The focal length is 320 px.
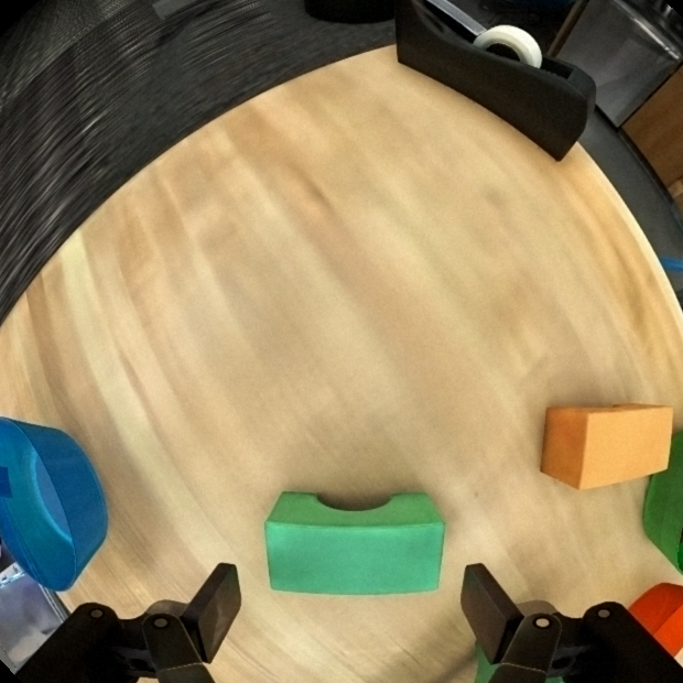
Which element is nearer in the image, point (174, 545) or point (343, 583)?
point (343, 583)

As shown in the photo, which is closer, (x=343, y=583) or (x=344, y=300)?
(x=343, y=583)

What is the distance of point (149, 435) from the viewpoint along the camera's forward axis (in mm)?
160

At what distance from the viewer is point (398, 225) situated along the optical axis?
0.547 ft

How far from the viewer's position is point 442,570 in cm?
14.5

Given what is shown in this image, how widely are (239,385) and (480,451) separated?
5.16 inches

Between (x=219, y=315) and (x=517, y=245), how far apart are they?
0.173m

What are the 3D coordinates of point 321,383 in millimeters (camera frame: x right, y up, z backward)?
(-10, -21, -159)

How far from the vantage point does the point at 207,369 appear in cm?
16.3

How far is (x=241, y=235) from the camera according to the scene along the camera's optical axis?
170 mm

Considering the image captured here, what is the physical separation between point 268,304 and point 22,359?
224 millimetres

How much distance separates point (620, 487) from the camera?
14.3 cm

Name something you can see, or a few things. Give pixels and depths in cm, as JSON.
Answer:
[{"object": "small orange block", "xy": [596, 452], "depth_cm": 11.1}, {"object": "black tape dispenser", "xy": [424, 29], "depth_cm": 13.8}, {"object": "blue bowl", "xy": [33, 523], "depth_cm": 13.9}, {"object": "small green arch", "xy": [378, 539], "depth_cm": 11.2}, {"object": "white tape roll", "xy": [515, 49], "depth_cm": 11.9}]

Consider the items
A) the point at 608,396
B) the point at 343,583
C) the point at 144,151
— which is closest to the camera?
the point at 343,583

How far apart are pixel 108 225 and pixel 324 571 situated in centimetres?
24.7

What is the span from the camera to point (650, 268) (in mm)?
157

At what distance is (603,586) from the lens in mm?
133

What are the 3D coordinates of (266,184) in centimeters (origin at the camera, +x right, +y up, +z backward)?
(-4.5, 9.3, -17.3)
